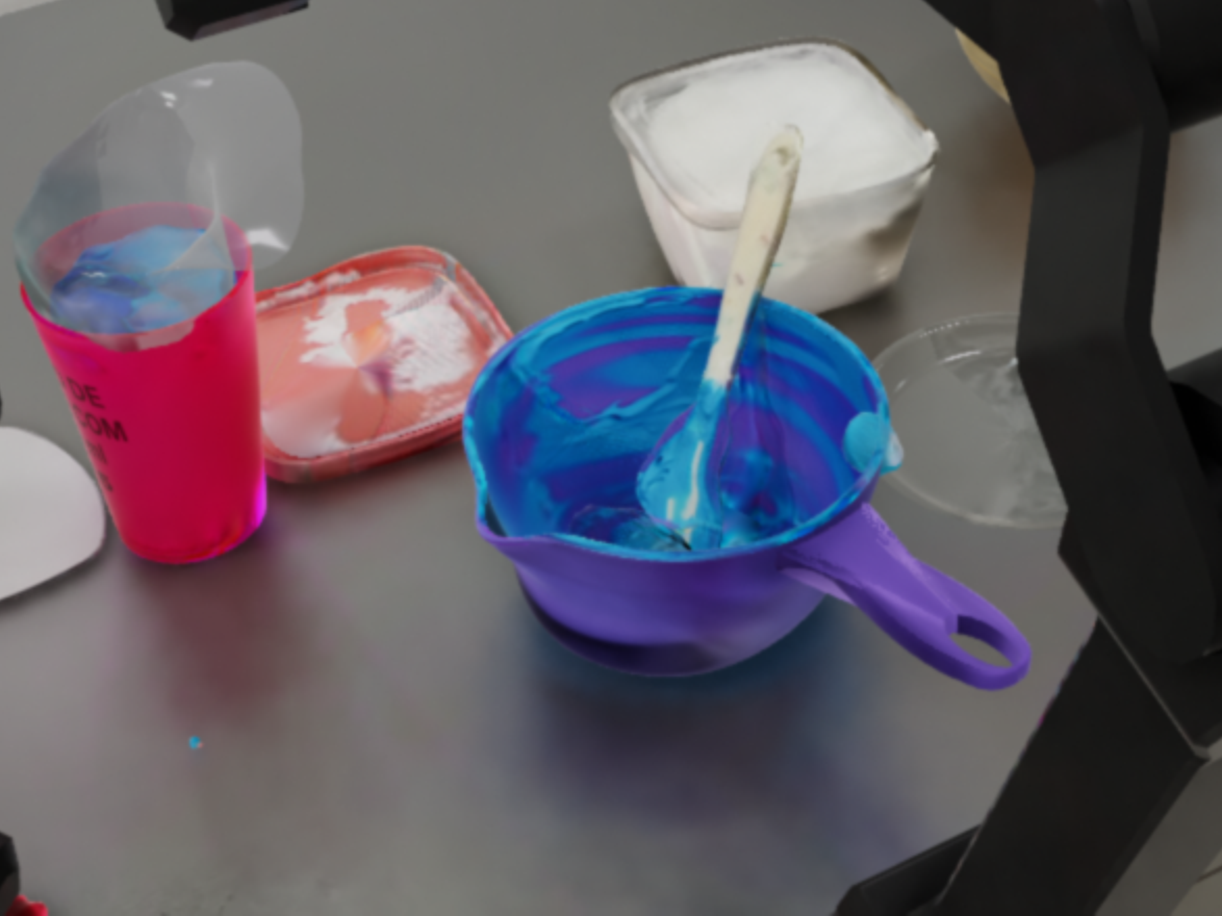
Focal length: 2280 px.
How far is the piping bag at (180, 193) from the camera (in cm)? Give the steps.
Physical span ≈ 12.6 cm
Endpoints: (35, 311), (293, 102)
Span in pixels = √((293 − 35)² + (311 − 102)²) = 332 px
Depth = focal length × physical span / span in pixels = 2280 × 12.6 / 332 = 86.5 cm
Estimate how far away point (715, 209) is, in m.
1.00
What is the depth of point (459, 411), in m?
1.00
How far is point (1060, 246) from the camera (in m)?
0.38
